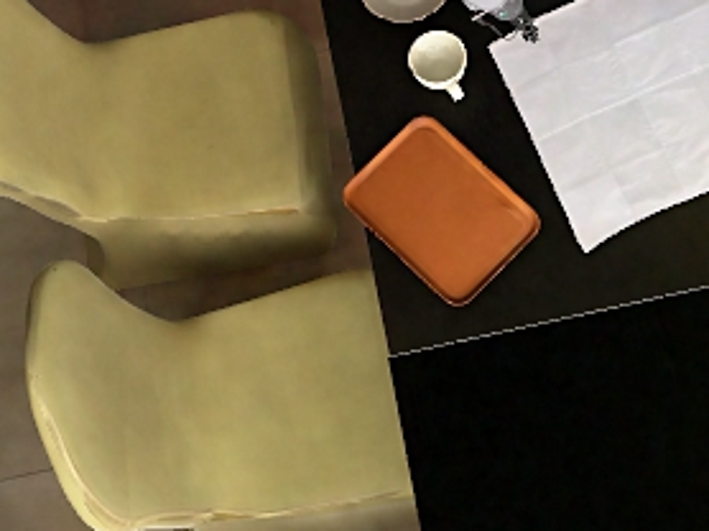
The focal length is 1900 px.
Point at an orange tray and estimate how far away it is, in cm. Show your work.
Location: (409, 197)
Opposite edges: (380, 151), (502, 268)
Size in the image = sqrt((502 - 380)^2 + (268 - 151)^2) = 169 px
Actual size: about 30.4 cm
Distance from the camera = focal length * actual size / size in the image = 1900 * 30.4 / 169 = 341.8 cm
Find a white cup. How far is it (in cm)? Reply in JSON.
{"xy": [439, 65], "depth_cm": 343.0}
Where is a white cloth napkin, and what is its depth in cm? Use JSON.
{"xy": [661, 100], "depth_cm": 337.4}
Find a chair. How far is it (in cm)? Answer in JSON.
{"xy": [271, 473], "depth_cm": 346.9}
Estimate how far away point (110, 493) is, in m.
3.08
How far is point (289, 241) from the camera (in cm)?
388.6
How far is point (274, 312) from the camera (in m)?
3.58
